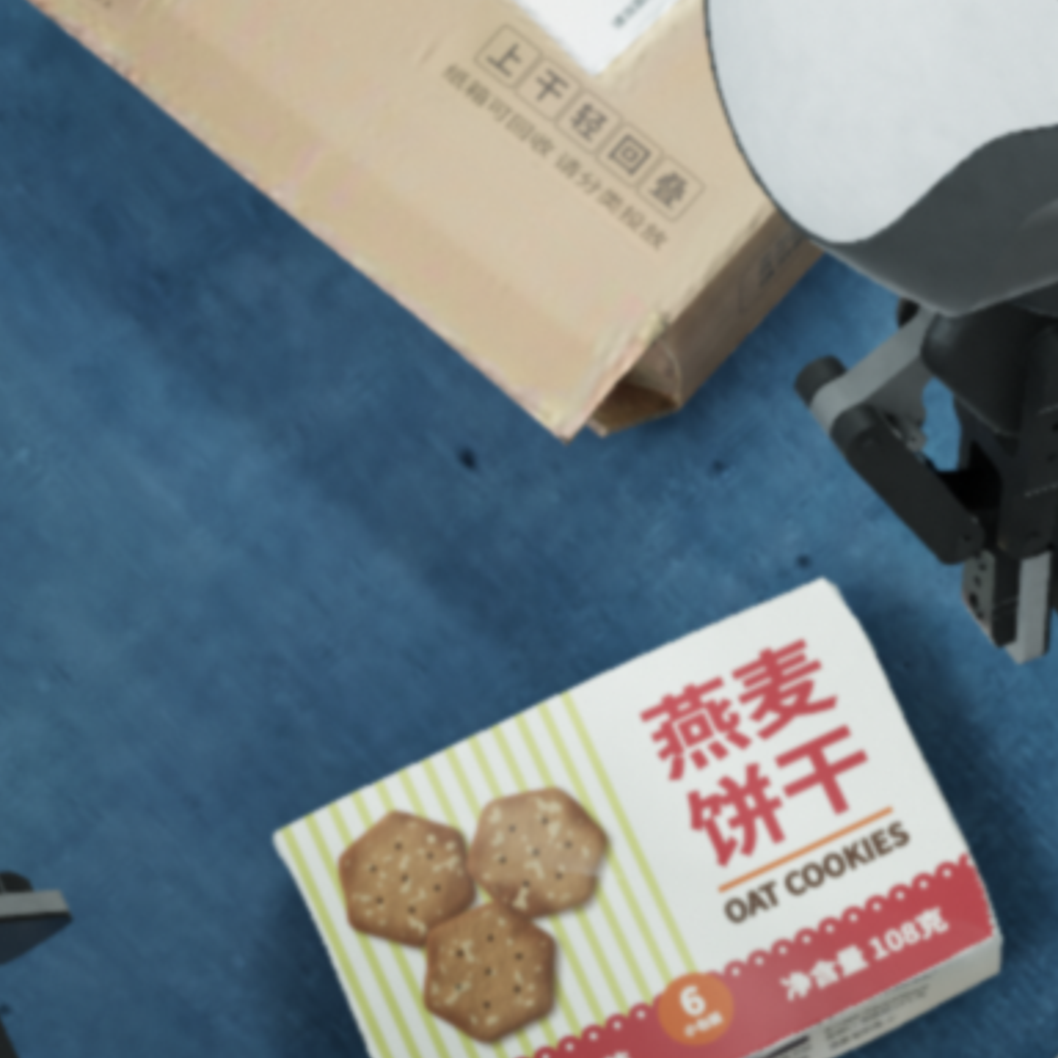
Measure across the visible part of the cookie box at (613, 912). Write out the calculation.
Actual span ≈ 15.1 cm
Opposite edges: (358, 1029), (930, 769)
Span in the image = √((930 − 358)² + (1029 − 769)²) = 628 px
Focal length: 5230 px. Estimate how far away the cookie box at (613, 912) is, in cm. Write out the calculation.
Distance from the camera = focal length × actual span ÷ span in the image = 5230 × 15.1 ÷ 628 = 125.8 cm
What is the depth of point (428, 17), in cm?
128.9
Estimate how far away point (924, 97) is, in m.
0.890
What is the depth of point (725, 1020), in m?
1.245
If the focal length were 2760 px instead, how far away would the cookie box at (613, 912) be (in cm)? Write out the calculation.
Distance from the camera = focal length × actual span ÷ span in the image = 2760 × 15.1 ÷ 628 = 66.4 cm
